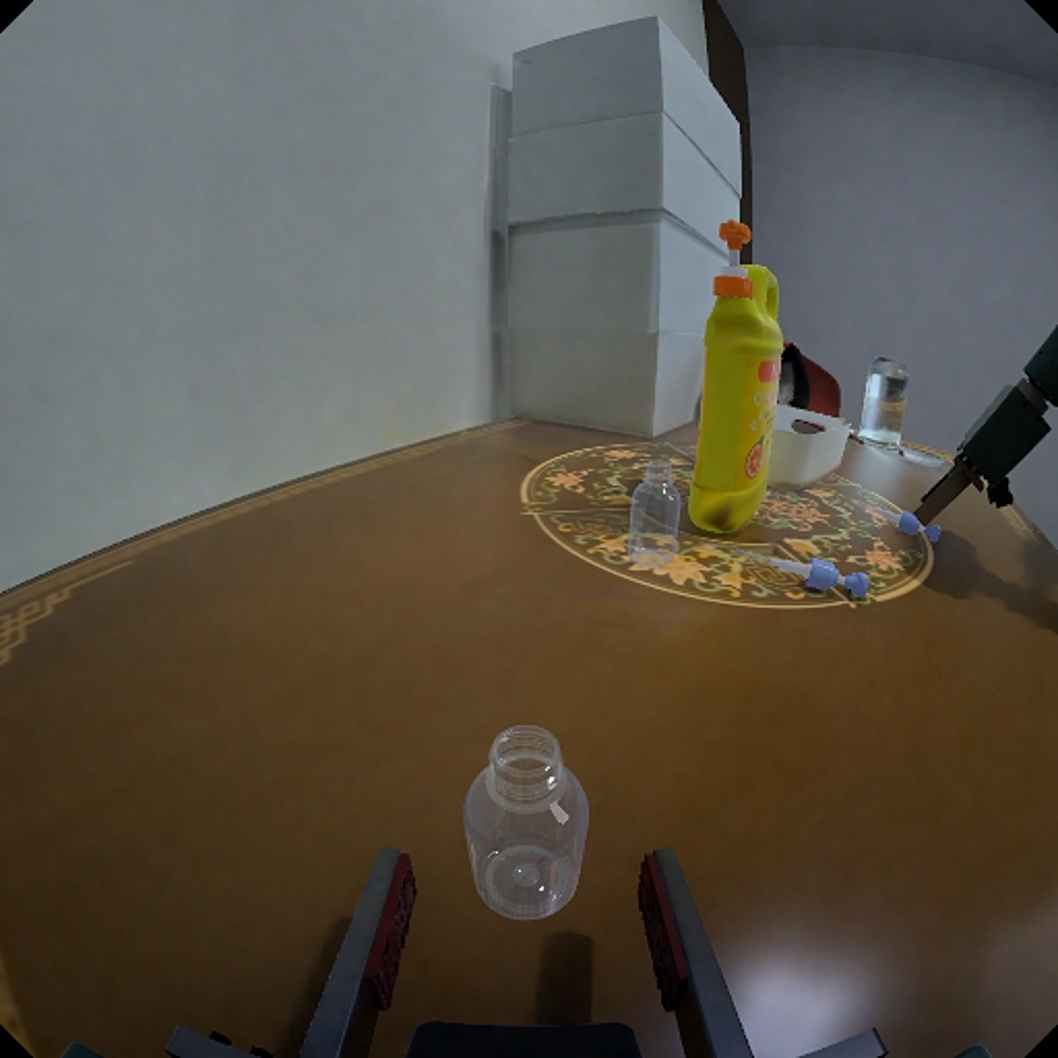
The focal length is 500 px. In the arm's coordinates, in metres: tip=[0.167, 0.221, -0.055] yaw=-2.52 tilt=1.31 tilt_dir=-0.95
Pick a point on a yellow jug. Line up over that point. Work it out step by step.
Yellow jug: pixel (755, 389)
Going straight down, the gripper lands at: (526, 930)
Offset right in the picture ≈ 0.174 m
Offset up in the picture ≈ 0.301 m
Picture right, in the arm's axes = (cos(yaw), sin(yaw)) = (cos(-2.52), sin(-2.52)) = (-0.813, -0.582)
Picture up, in the arm's axes = (-sin(yaw), cos(yaw)) = (0.582, -0.813)
Move = offset right · picture right + offset up · picture up = 0.174 · (-0.813, -0.582) + 0.301 · (0.582, -0.813) = (0.034, -0.346) m
Target = tip + move = (0.167, 0.221) + (0.034, -0.346) = (0.201, -0.125) m
Length of the move = √(0.034² + (-0.346)²) = 0.348 m
Already lined up (within 0.02 m)? 0.348 ≥ 0.02, so no
